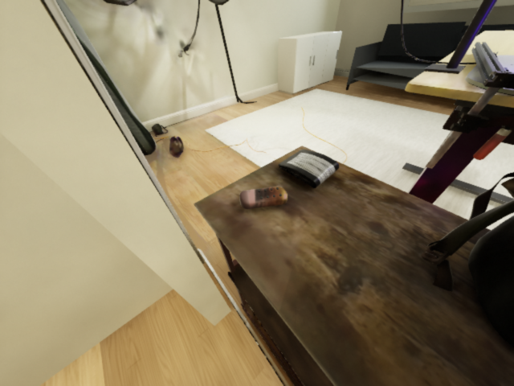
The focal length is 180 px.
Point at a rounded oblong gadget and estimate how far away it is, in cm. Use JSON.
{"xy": [279, 198], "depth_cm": 35.4}
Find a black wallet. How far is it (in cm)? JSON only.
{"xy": [305, 162], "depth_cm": 42.0}
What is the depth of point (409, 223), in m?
0.317
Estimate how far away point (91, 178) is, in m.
0.254
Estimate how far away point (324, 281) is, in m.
0.257
